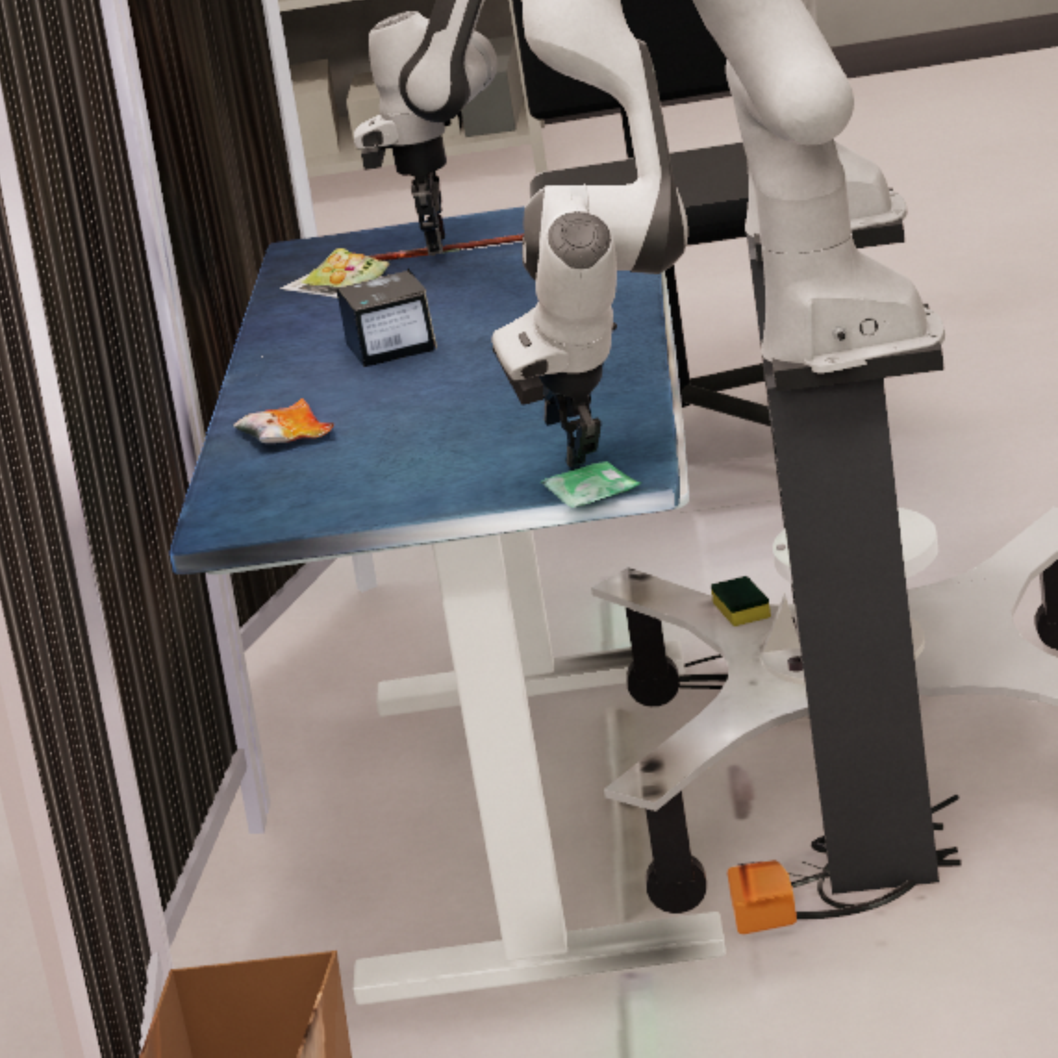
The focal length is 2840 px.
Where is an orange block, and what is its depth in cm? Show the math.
Pixel: (773, 903)
Endpoints: (732, 901), (792, 889)
Size in pixels = sqrt((792 - 732)^2 + (901 - 889)^2) = 61 px
Actual size: about 8.0 cm
Depth = focal length * actual size / size in pixels = 2840 * 8.0 / 61 = 372.5 cm
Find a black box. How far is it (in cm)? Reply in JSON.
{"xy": [375, 310], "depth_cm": 373.3}
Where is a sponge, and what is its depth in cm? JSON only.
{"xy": [742, 599], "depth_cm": 406.5}
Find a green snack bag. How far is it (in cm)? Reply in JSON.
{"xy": [334, 269], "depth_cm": 409.8}
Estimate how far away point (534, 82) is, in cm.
529.0
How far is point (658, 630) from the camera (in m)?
4.245
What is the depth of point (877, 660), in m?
3.595
